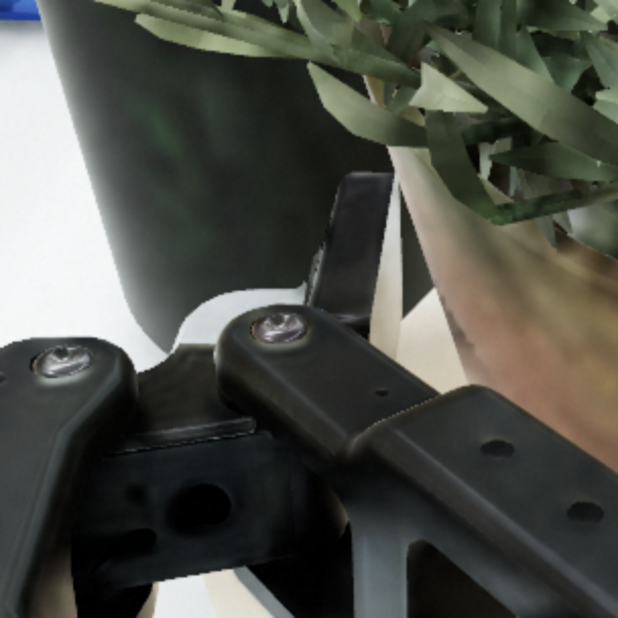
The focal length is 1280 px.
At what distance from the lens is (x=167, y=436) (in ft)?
0.37

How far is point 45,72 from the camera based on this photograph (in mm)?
327

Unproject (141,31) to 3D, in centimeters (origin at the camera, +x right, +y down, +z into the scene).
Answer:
(-2.5, -4.1, 18.8)

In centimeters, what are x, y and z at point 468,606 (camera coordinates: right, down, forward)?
(1.3, 2.3, 10.2)

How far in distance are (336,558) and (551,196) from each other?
0.150 feet

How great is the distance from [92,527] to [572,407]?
45 millimetres

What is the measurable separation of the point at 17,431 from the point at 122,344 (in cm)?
16.5

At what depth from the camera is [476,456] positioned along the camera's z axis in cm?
9.1

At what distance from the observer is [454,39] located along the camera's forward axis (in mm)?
79

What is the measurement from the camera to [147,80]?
0.20 meters

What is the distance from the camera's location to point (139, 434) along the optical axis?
0.11 meters

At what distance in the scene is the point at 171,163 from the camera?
209 mm

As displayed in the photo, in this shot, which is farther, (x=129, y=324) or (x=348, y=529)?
(x=129, y=324)

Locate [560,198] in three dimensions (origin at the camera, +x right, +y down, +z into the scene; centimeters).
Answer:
(1.9, -0.8, 9.5)

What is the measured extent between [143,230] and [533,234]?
5.37 inches

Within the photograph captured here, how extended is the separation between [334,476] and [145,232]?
0.13 meters

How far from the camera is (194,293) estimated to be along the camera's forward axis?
0.773 ft

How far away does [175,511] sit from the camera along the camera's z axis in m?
0.12

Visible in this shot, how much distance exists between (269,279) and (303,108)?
40mm
